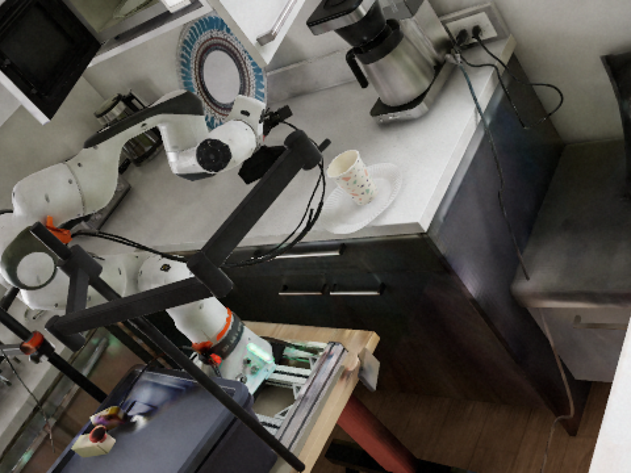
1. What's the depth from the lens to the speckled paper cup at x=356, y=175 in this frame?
1.71 m.
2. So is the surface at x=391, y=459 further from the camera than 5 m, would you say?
No.
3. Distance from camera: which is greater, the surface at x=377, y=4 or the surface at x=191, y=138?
The surface at x=377, y=4.
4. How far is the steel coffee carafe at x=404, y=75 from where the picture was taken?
1.86 m.
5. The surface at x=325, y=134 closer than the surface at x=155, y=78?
Yes.
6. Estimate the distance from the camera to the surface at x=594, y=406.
2.12 m.
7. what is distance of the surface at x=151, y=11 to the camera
1.96 m.
